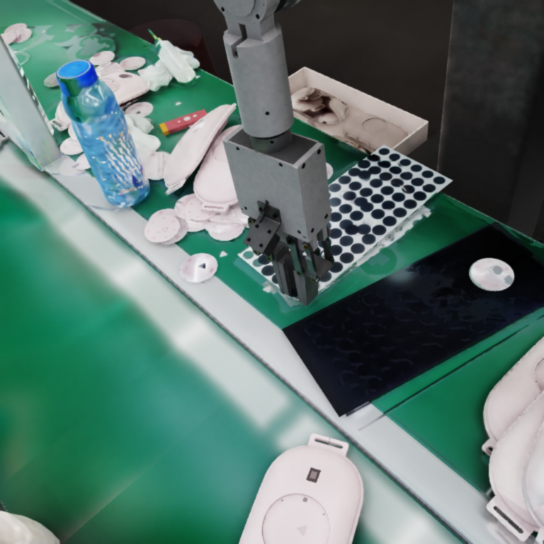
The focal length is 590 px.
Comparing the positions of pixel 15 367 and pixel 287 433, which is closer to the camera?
pixel 287 433

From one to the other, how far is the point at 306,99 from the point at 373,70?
3.142ft

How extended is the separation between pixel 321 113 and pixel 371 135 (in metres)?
0.162

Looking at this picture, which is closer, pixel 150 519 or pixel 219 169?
pixel 150 519

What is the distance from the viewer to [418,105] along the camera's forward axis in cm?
216.5

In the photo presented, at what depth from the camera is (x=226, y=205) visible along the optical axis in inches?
31.98

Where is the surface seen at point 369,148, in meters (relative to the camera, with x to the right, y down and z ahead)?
(0.232, -0.294, 1.406)

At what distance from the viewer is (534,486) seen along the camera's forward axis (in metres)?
0.479

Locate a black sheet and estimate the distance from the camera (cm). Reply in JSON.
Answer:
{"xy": [394, 338], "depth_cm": 65.5}

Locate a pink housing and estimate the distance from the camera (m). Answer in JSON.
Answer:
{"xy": [321, 501], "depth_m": 0.528}

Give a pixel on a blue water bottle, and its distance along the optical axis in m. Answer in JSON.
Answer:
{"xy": [122, 175], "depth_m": 0.817}

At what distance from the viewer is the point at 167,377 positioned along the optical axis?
26.53 inches

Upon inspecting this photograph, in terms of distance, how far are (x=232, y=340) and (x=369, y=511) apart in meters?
0.245

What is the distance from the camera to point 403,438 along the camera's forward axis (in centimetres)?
58.4

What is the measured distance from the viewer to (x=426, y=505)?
21.58 inches

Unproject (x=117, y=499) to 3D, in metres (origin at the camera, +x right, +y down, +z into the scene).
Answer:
(-0.154, 0.227, 0.589)

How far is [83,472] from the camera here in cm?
61.2

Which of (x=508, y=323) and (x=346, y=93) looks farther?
(x=346, y=93)

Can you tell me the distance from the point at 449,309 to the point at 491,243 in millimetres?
117

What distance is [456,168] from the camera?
948mm
